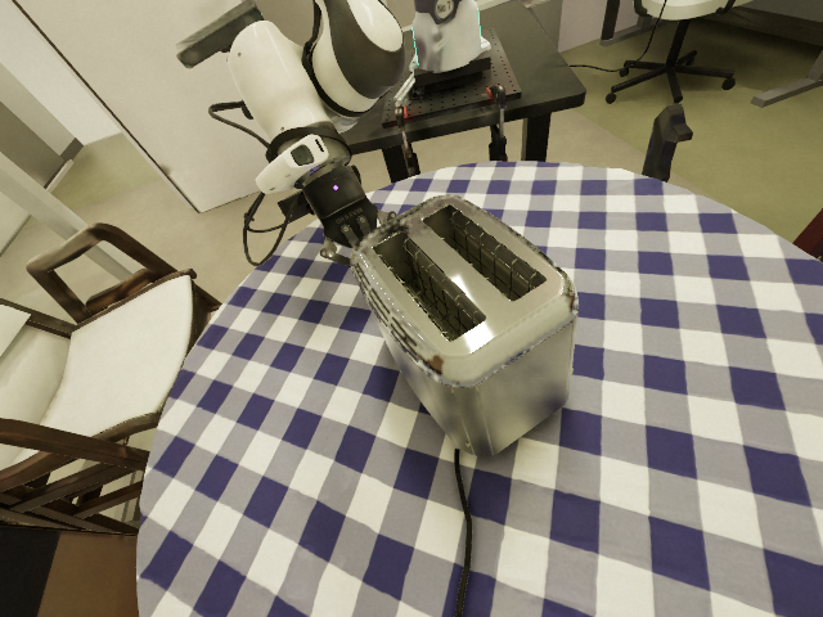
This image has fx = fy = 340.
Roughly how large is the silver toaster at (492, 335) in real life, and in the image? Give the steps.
Physical size ≈ 25.4 cm
Endpoints: (404, 212), (549, 415)
Apparent size = √((549 - 404)² + (415 - 212)²) = 249 px
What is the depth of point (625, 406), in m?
0.375
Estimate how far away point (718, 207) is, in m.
0.511
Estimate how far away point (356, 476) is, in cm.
39.3
